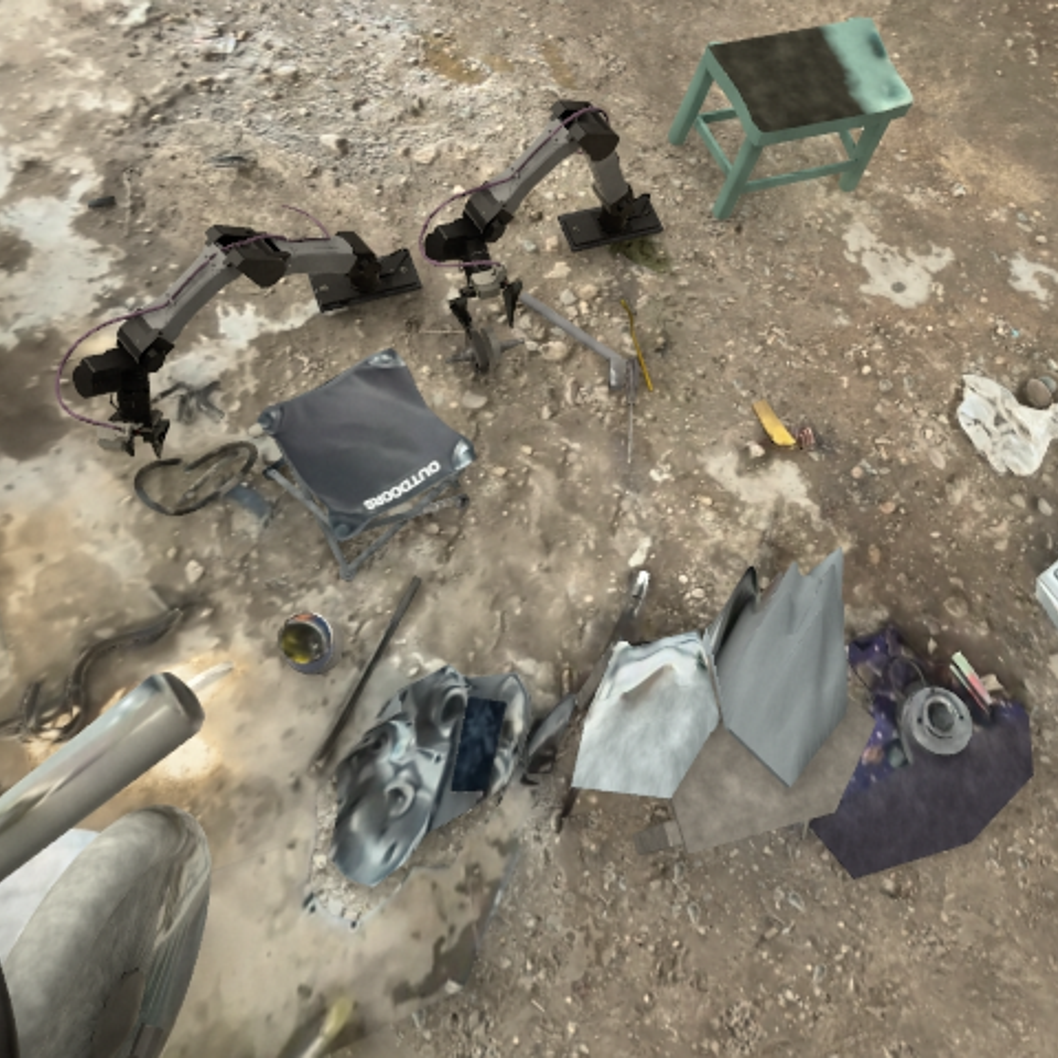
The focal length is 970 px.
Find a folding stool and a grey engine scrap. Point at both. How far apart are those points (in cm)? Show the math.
Folding stool: pixel (375, 411), depth ≈ 179.4 cm
Grey engine scrap: pixel (371, 818), depth ≈ 167.4 cm
Difference in the image plane ≈ 72.0 cm
Depth difference = 179.4 − 167.4 = 12.0 cm
Total distance = √(difference in the image plane² + depth difference²) = √(72.0² + 12.0²) = 73.0 cm
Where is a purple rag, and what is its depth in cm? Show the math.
Pixel: (913, 792)
Edges: (908, 861), (949, 663)
Size in the image = √((949 − 908)² + (861 − 663)²) = 202 px
Actual size ≈ 40.4 cm
Distance = focal length × actual size / size in the image = 970 × 40.4 / 202 = 194.0 cm
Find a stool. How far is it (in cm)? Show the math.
Pixel: (783, 104)
Edges: (670, 141), (910, 88)
Size in the image = √((910 − 670)² + (141 − 88)²) = 246 px
Actual size ≈ 54.3 cm
Distance = focal length × actual size / size in the image = 970 × 54.3 / 246 = 214.1 cm
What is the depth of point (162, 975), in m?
1.465
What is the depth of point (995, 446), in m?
2.148
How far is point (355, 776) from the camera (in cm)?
170.3
